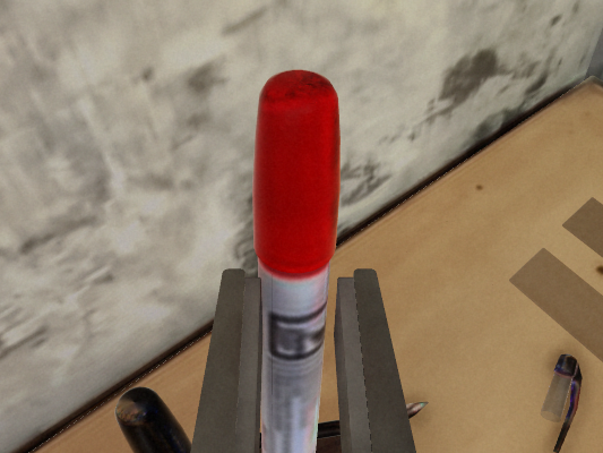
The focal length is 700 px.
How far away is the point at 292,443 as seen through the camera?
0.565ft

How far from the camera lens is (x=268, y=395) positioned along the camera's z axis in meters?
0.162

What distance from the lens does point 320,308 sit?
0.142 meters

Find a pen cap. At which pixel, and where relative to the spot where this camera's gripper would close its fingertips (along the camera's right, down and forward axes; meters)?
(549, 409), offset (0.112, 0.066, 0.176)

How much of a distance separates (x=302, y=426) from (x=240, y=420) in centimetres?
6.2

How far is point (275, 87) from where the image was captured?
0.364 ft

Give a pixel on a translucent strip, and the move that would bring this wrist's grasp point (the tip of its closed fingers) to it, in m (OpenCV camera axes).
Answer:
(567, 299), offset (0.134, 0.021, 0.214)

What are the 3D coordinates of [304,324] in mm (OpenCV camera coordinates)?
(1, 20, 142)

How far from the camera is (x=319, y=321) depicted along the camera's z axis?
0.145 m

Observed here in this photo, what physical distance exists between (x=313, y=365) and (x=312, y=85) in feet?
0.222

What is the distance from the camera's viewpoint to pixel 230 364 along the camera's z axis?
4.60 inches

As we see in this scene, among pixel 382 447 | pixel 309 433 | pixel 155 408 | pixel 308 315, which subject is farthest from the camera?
pixel 155 408

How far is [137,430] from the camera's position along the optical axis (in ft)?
0.627

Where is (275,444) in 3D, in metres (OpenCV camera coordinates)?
(-0.006, 0.054, 0.174)

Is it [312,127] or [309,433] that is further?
[309,433]

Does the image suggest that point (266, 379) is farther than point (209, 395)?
Yes

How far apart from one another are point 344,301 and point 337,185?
22mm

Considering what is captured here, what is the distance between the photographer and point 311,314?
5.55 inches
